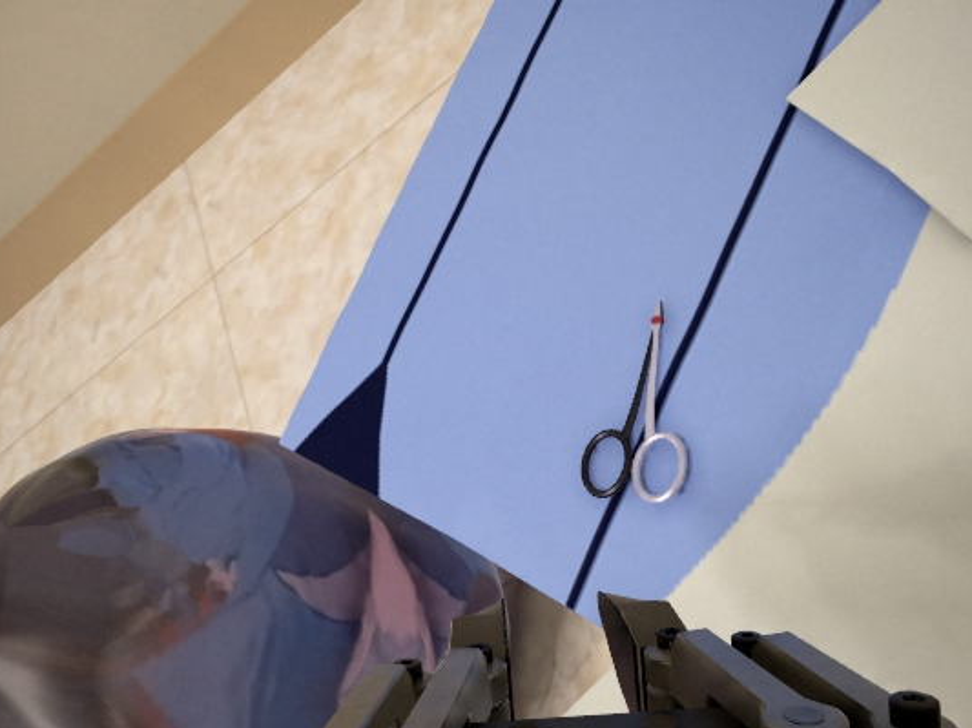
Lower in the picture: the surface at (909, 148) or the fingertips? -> the fingertips
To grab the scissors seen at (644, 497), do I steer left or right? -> right
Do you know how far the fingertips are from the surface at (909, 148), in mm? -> 194
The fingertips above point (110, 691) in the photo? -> yes
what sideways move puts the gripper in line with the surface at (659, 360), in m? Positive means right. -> 0.047
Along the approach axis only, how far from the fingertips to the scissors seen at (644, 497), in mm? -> 81
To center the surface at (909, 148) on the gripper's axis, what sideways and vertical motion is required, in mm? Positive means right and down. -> [124, -129]
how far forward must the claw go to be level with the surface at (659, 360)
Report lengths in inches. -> 4.0
